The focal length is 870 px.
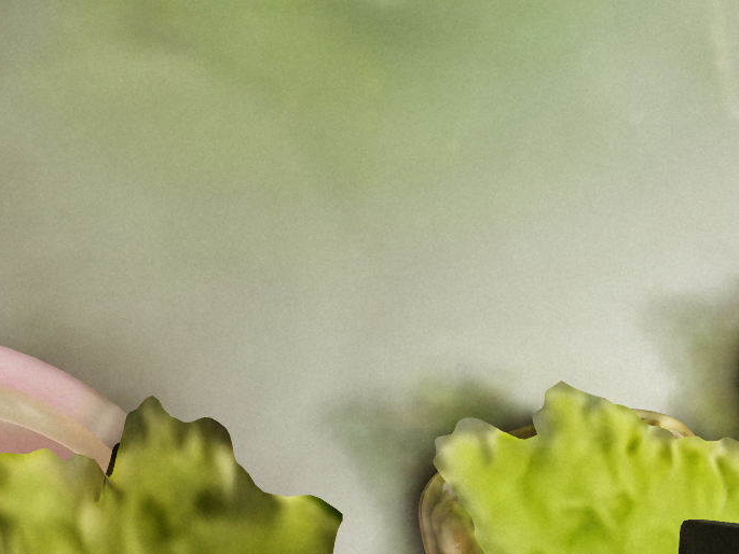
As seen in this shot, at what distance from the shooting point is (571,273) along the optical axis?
27.4 centimetres

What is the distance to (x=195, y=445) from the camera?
163 millimetres

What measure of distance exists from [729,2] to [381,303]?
163mm

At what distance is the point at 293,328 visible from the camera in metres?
0.270

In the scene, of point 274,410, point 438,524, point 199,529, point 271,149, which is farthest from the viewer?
point 271,149

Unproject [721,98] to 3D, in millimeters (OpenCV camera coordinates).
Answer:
(118, -60, 291)

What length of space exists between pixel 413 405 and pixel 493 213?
6.7cm

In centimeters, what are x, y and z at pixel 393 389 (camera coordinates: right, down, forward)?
(0.7, 3.4, 26.4)

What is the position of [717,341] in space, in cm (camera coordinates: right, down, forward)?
(10.7, 2.0, 26.8)

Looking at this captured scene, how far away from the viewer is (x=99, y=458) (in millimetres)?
187

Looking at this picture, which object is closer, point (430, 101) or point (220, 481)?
point (220, 481)

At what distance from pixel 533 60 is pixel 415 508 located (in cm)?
15.3

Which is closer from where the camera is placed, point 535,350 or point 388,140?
point 535,350

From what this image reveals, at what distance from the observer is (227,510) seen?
15.8cm

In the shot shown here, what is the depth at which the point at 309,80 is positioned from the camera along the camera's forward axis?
29.4 cm

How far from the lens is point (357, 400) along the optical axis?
26.3 centimetres

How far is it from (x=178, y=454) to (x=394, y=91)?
0.553 ft

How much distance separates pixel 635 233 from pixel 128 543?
7.34 inches

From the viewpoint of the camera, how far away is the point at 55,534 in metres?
0.171

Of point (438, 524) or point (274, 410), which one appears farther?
point (274, 410)

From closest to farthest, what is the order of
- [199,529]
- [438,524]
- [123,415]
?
[199,529] < [123,415] < [438,524]

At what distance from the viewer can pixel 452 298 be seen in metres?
0.272

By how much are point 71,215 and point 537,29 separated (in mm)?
169
